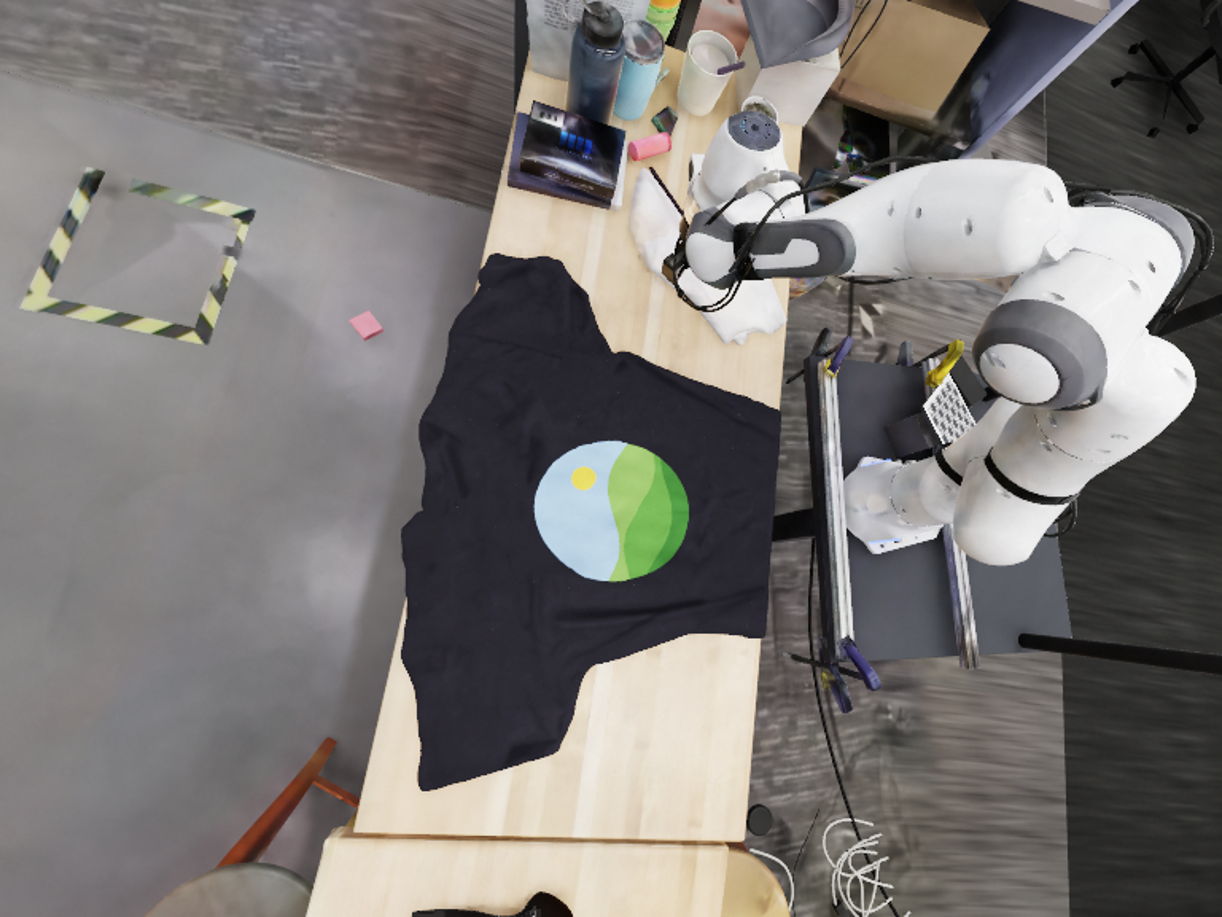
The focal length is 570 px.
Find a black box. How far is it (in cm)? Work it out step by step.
Pixel: (570, 136)
Opposite edges: (525, 135), (620, 164)
Size in the image = sqrt((620 - 525)**2 + (164 - 135)**2) = 99 px
Real size ~ 17.5 cm
Depth = focal length * real size / size in the image = 570 * 17.5 / 99 = 100.8 cm
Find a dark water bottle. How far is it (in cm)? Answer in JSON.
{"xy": [599, 67], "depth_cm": 96.5}
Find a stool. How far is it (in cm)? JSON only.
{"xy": [266, 890], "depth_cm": 100.2}
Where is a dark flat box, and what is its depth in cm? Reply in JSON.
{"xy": [527, 180], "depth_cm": 104.2}
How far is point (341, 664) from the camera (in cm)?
168.2
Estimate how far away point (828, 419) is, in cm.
108.5
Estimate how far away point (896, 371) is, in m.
1.20
